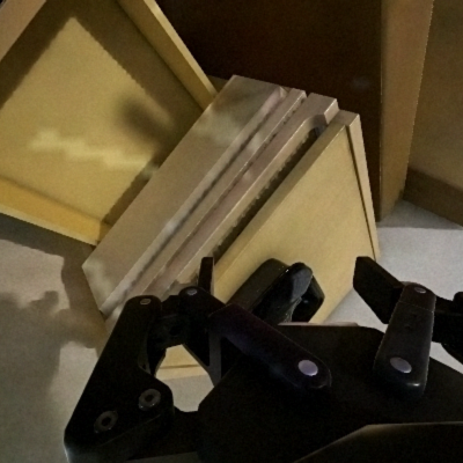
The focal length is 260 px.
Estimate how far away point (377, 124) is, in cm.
42.0
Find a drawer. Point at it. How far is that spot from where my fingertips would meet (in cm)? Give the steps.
Where the fingertips would meet: pixel (281, 261), depth ≈ 16.9 cm
Drawer: pixel (199, 168), depth ≈ 35.3 cm
Forward = object depth - fingertip depth = 35.3 - 16.9 = 18.4 cm
Right of the fingertips ≈ -7.9 cm
Down from the fingertips ≈ -10.7 cm
Distance = sqrt(forward^2 + right^2 + down^2) = sqrt(18.4^2 + (-7.9)^2 + (-10.7)^2) = 22.7 cm
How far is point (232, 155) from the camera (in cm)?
34.0
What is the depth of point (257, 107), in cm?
34.1
